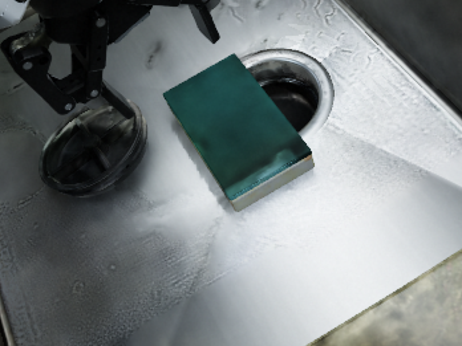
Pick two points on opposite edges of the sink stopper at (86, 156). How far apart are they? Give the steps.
Real span ≈ 9.8 cm
Endpoints: (54, 189), (138, 106)
Span in pixels = √((138 − 54)² + (189 − 106)²) = 118 px
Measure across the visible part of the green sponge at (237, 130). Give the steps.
Real span ≈ 7.3 cm
Endpoints: (199, 155), (276, 106)
Span in pixels = √((276 − 199)² + (155 − 106)²) = 91 px
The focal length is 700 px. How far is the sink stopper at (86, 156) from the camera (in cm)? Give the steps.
Distance = focal length × real span ÷ span in pixels = 700 × 9.8 ÷ 118 = 58.1 cm
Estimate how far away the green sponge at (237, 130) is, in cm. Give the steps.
Distance = focal length × real span ÷ span in pixels = 700 × 7.3 ÷ 91 = 56.2 cm
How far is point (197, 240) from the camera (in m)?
0.537
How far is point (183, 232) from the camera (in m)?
0.544
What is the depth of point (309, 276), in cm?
49.3
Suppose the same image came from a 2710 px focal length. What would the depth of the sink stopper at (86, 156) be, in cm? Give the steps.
Distance = focal length × real span ÷ span in pixels = 2710 × 9.8 ÷ 118 = 225.1 cm
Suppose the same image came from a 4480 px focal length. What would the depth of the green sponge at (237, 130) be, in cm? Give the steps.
Distance = focal length × real span ÷ span in pixels = 4480 × 7.3 ÷ 91 = 359.4 cm
